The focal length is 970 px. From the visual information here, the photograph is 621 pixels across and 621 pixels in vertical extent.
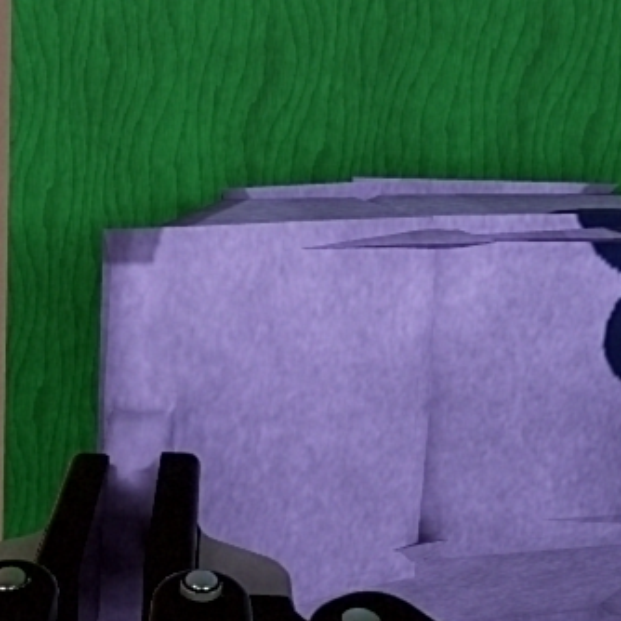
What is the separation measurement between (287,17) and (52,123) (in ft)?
0.25

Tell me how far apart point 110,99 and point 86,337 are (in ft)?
0.24

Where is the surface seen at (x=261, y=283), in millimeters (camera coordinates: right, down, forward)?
(-10, -5, 184)

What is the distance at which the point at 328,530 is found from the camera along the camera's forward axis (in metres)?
0.21

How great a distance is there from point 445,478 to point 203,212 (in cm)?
8.2

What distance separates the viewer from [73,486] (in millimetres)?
146

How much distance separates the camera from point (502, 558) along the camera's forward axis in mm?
253

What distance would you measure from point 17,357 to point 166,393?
150 millimetres

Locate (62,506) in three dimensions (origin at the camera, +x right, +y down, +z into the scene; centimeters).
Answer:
(-3.6, 2.8, 14.0)

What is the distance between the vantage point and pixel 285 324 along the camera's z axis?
7.47 inches

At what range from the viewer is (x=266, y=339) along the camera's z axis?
187mm

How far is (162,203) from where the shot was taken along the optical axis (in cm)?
29.1

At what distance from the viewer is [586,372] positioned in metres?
0.23

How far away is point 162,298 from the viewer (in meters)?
0.17

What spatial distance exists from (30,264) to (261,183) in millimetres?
75

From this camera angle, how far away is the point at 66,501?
141 millimetres

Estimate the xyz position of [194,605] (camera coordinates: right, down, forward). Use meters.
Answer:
(-0.014, 0.034, 0.115)

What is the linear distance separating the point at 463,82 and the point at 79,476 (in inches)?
7.36
